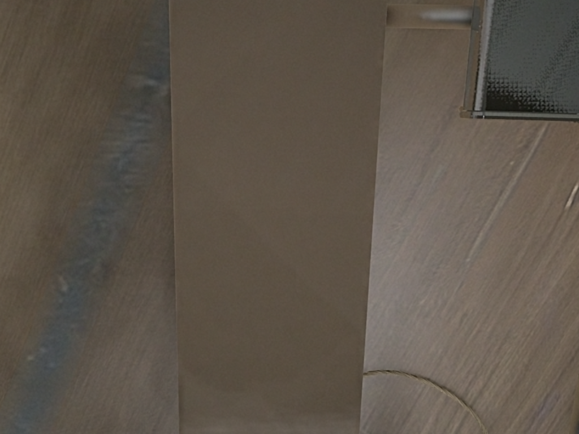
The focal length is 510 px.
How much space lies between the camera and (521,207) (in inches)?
9.16

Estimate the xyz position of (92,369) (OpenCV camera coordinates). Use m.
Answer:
(-0.095, 0.074, 0.245)

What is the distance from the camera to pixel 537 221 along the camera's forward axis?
0.23 m

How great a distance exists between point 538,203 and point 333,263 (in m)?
0.20

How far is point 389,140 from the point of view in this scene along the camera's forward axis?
0.22 metres

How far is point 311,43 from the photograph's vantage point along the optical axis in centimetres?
6.3

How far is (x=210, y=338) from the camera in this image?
7.3cm

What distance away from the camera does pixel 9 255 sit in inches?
9.05

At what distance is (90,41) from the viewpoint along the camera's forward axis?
20.9cm

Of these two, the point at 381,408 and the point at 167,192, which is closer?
the point at 167,192

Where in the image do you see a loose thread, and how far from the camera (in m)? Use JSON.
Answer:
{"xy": [449, 394], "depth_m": 0.251}

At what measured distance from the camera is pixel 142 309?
23.8 cm

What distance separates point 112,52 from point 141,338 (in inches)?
5.12

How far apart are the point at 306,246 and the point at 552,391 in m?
0.24

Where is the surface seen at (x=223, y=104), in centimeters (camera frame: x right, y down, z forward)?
(-0.9, -1.5, 6.6)

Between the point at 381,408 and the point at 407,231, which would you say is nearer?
the point at 407,231

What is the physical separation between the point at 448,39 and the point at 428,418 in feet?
0.60

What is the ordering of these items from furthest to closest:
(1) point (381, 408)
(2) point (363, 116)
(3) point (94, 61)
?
(1) point (381, 408), (3) point (94, 61), (2) point (363, 116)
